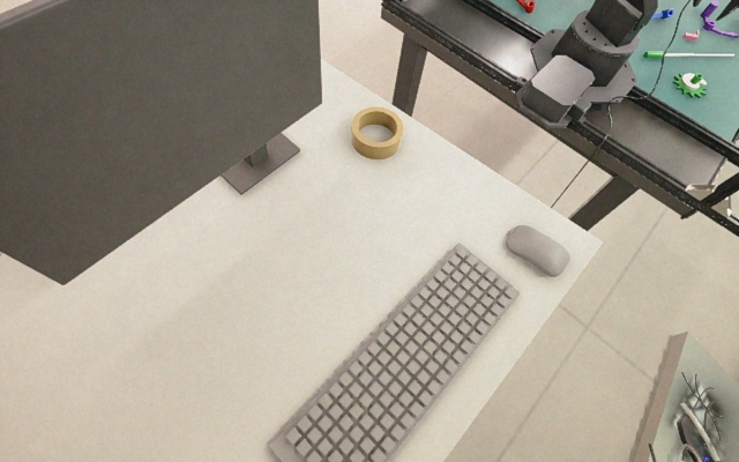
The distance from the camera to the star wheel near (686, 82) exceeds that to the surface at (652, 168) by 4.7 inches.
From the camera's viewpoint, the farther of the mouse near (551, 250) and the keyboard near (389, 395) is the mouse.
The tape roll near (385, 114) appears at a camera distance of 29.5 inches.
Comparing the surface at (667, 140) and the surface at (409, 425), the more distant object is the surface at (667, 140).
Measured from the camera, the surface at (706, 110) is 32.9 inches away.
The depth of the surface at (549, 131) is 35.1 inches.
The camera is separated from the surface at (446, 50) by 34.1 inches.
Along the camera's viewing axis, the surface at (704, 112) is 32.8 inches out.
